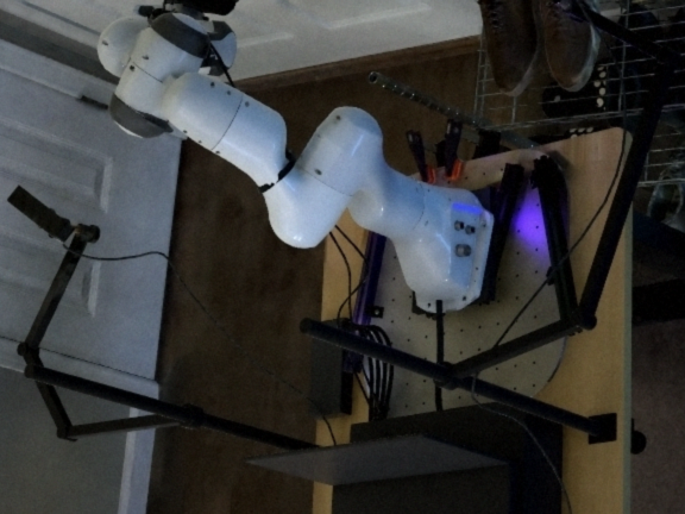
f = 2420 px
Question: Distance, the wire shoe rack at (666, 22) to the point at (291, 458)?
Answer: 5 ft.

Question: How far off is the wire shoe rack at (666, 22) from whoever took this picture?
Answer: 17 ft.

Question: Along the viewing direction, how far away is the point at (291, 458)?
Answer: 13 ft.

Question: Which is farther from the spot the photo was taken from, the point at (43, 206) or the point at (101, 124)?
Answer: The point at (101, 124).

